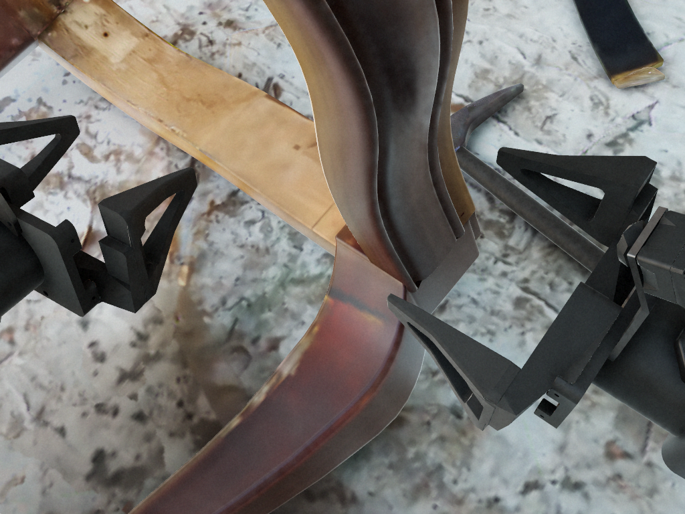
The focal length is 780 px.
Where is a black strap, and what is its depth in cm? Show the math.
Pixel: (628, 55)
Edge pixels: (594, 52), (642, 26)
Apparent size = √((642 - 594)² + (52 - 26)²) = 55 px
Actual size ≈ 4.2 cm
Distance from the camera = focal length × actual size / apparent size = 780 × 4.2 / 55 = 59.6 cm
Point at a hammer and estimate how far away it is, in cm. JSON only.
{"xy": [497, 185], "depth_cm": 54.0}
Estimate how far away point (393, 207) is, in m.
0.361
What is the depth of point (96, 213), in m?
0.608
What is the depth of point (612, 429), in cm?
47.1
